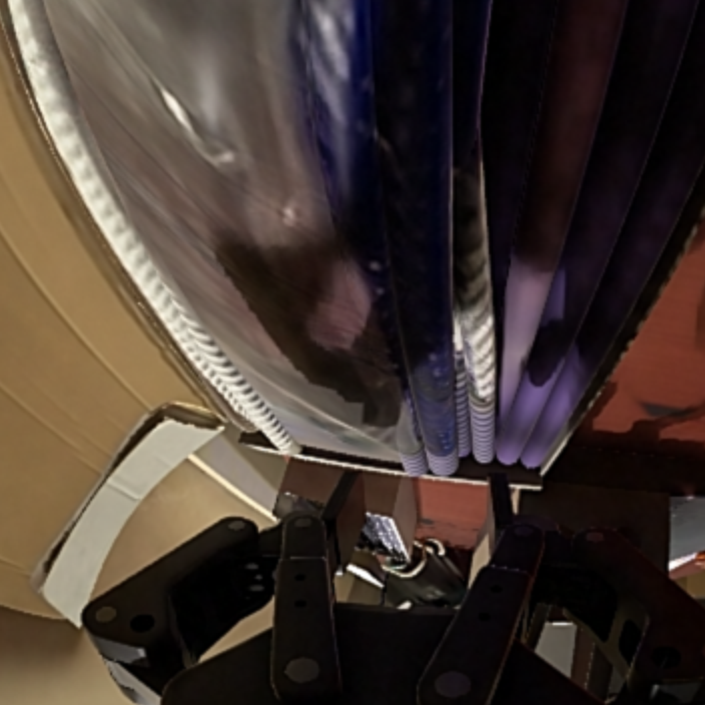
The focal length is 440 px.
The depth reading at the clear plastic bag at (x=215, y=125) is seventy millimetres.
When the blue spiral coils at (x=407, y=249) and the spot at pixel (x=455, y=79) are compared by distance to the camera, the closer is the spot at pixel (x=455, y=79).
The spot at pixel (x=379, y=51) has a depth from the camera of sixty-one millimetres.
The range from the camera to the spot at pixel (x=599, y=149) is eighty-three millimetres.
